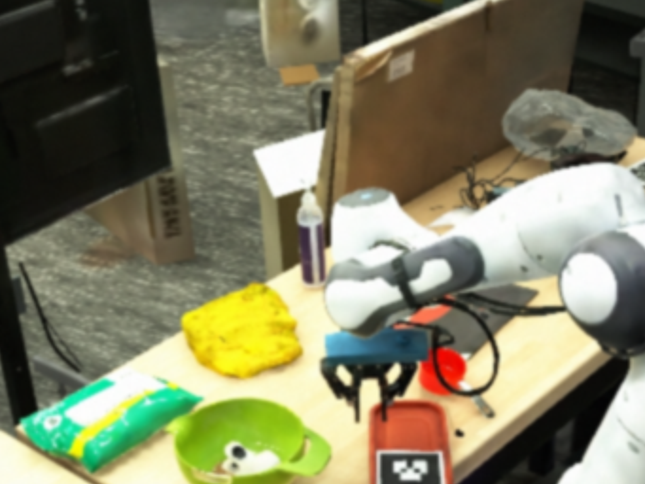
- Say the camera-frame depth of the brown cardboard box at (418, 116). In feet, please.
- 8.0 ft
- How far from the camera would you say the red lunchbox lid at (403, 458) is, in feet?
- 5.8 ft
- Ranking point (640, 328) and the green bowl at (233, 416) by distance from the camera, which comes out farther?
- The green bowl at (233, 416)
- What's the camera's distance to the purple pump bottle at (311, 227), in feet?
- 7.2 ft
